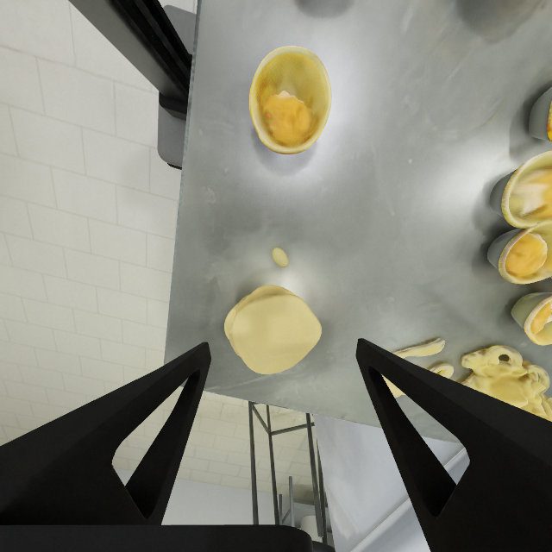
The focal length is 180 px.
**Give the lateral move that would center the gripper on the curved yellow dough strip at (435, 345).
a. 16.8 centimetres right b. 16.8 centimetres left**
a

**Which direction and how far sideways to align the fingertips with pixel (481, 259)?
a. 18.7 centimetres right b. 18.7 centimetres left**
a

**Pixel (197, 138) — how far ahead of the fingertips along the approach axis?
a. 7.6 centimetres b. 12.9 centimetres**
a

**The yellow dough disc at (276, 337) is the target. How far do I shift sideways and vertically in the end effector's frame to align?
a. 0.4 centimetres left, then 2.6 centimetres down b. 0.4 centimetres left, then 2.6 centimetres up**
a

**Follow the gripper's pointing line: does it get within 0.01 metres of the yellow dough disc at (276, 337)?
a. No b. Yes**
a

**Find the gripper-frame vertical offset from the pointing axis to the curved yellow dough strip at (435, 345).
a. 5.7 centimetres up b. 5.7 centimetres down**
b

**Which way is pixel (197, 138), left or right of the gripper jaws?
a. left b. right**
a

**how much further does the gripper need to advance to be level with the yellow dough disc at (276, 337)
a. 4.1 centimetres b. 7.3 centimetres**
a

